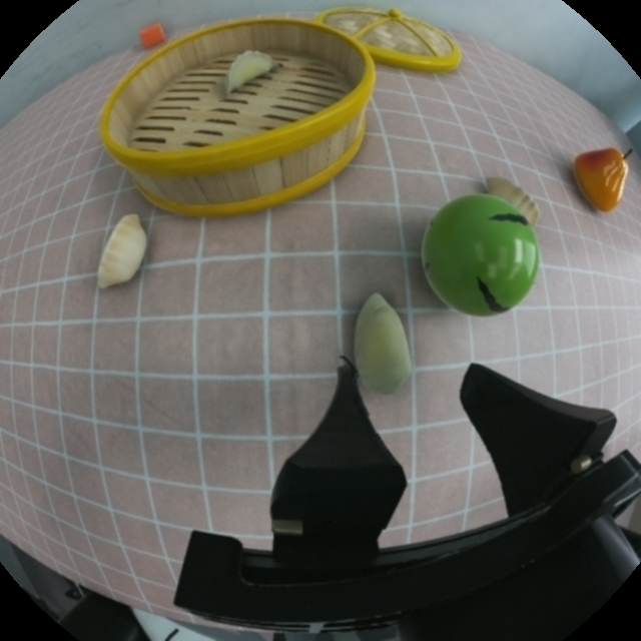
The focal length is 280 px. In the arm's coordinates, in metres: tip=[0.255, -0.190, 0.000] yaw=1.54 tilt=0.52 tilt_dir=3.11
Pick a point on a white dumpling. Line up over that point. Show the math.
White dumpling: at (115, 260)
Where the gripper would land: (397, 379)
Error right in the image ~ -0.183 m
Error up in the image ~ 0.068 m
Image right, in the arm's axes = (cos(yaw), sin(yaw)) = (cos(1.54), sin(1.54)) = (0.031, 1.000)
Image up, in the arm's axes = (-sin(yaw), cos(yaw)) = (-1.000, 0.031)
Move = error right * image right + error up * image up = -0.183 * (0.031, 1.000) + 0.068 * (-1.000, 0.031) = (-0.074, -0.181) m
New position = tip + move = (0.255, -0.190) + (-0.074, -0.181) = (0.181, -0.371) m
Length of the move = sqrt((-0.074)**2 + (-0.181)**2) = 0.196 m
Lined up already (within 0.02 m)? 0.196 >= 0.02, so no
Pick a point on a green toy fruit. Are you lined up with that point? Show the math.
Green toy fruit: at (465, 263)
Where the gripper would land: (397, 379)
Error right in the image ~ 0.027 m
Error up in the image ~ 0.056 m
Image right, in the arm's axes = (cos(yaw), sin(yaw)) = (cos(1.54), sin(1.54)) = (0.031, 1.000)
Image up, in the arm's axes = (-sin(yaw), cos(yaw)) = (-1.000, 0.031)
Move = error right * image right + error up * image up = 0.027 * (0.031, 1.000) + 0.056 * (-1.000, 0.031) = (-0.055, 0.029) m
New position = tip + move = (0.255, -0.190) + (-0.055, 0.029) = (0.200, -0.161) m
Length of the move = sqrt((-0.055)**2 + 0.029**2) = 0.062 m
Lined up (within 0.02 m)? 0.062 >= 0.02, so no
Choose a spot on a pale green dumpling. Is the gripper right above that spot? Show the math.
Pale green dumpling: at (382, 332)
Where the gripper would land: (397, 379)
Error right in the image ~ -0.007 m
Error up in the image ~ 0.026 m
Image right, in the arm's axes = (cos(yaw), sin(yaw)) = (cos(1.54), sin(1.54)) = (0.031, 1.000)
Image up, in the arm's axes = (-sin(yaw), cos(yaw)) = (-1.000, 0.031)
Move = error right * image right + error up * image up = -0.007 * (0.031, 1.000) + 0.026 * (-1.000, 0.031) = (-0.026, -0.006) m
New position = tip + move = (0.255, -0.190) + (-0.026, -0.006) = (0.229, -0.196) m
Length of the move = sqrt((-0.026)**2 + (-0.006)**2) = 0.027 m
Lined up (within 0.02 m)? 0.027 >= 0.02, so no
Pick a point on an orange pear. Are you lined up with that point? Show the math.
Orange pear: at (590, 178)
Where the gripper would land: (397, 379)
Error right in the image ~ 0.273 m
Error up in the image ~ 0.208 m
Image right, in the arm's axes = (cos(yaw), sin(yaw)) = (cos(1.54), sin(1.54)) = (0.031, 1.000)
Image up, in the arm's axes = (-sin(yaw), cos(yaw)) = (-1.000, 0.031)
Move = error right * image right + error up * image up = 0.273 * (0.031, 1.000) + 0.208 * (-1.000, 0.031) = (-0.200, 0.279) m
New position = tip + move = (0.255, -0.190) + (-0.200, 0.279) = (0.055, 0.089) m
Length of the move = sqrt((-0.200)**2 + 0.279**2) = 0.343 m
Lined up (within 0.02 m)? 0.343 >= 0.02, so no
